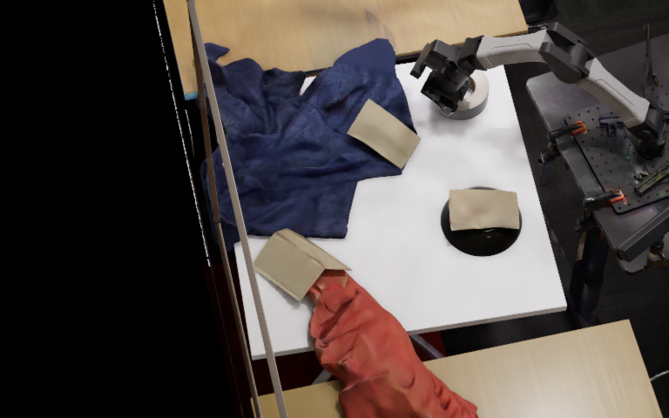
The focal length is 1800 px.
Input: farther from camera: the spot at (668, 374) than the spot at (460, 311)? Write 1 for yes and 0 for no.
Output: 1
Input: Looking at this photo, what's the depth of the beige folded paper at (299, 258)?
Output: Around 14.2 ft.
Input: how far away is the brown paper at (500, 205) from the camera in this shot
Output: Around 14.3 ft.
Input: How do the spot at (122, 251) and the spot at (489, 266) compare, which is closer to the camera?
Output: The spot at (489, 266).
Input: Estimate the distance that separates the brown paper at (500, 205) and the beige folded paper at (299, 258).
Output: Around 1.7 ft.
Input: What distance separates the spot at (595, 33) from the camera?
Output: Around 18.3 ft.
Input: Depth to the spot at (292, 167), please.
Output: Around 14.7 ft.
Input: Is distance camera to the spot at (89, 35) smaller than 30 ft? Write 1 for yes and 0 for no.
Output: 1
